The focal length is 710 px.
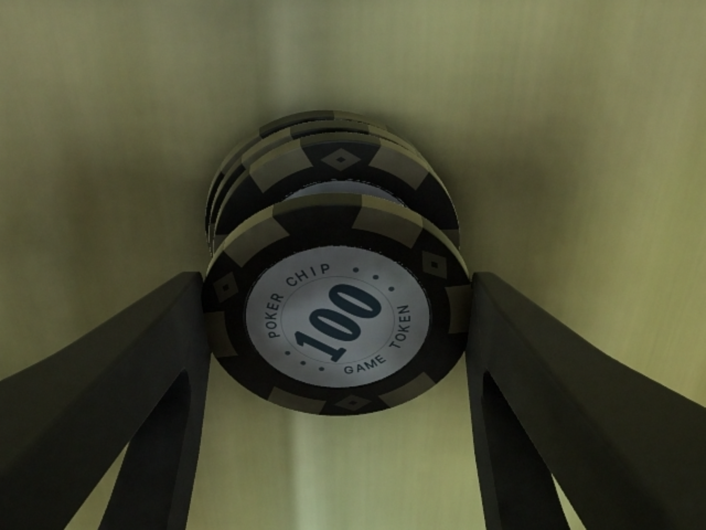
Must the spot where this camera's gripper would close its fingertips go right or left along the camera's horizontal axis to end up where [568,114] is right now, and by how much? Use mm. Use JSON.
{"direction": "right", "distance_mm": 38}

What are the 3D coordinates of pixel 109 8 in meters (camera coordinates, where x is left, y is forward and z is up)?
(0.034, 0.100, 0.036)

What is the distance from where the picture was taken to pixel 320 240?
95 mm

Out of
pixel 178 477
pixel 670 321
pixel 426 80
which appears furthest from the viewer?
pixel 670 321

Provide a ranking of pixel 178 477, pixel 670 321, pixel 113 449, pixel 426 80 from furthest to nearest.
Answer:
pixel 670 321 → pixel 426 80 → pixel 178 477 → pixel 113 449

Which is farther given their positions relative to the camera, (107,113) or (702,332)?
(702,332)

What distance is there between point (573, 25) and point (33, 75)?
0.081 meters

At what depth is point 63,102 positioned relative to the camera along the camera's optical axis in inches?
4.21

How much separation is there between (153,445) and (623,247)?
0.091 metres

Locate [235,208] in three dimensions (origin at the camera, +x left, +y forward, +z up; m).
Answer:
(0.018, 0.108, 0.009)

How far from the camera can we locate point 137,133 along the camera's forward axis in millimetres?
111

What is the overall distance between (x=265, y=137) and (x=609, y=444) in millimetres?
74

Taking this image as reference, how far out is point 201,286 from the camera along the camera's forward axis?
0.101m

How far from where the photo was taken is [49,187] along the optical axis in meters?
0.114

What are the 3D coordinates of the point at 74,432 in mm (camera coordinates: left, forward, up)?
(23, 59, -14)

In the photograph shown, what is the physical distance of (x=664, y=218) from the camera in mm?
130

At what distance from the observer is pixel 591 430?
0.182 feet

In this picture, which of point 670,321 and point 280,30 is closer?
point 280,30

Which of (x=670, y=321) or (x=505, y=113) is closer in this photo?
(x=505, y=113)

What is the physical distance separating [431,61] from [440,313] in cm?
3.9

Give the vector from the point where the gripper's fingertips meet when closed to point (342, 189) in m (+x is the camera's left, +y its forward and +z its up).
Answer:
(-0.001, 0.003, 0.018)

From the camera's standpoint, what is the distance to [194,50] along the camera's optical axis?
104 millimetres

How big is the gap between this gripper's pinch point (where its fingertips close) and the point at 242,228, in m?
0.020

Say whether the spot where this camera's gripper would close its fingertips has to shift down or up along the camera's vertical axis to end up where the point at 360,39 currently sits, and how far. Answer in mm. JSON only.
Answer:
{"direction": "up", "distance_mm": 40}

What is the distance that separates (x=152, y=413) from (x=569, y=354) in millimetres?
54

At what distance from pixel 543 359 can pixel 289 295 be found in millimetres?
43

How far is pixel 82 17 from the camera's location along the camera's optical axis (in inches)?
3.95
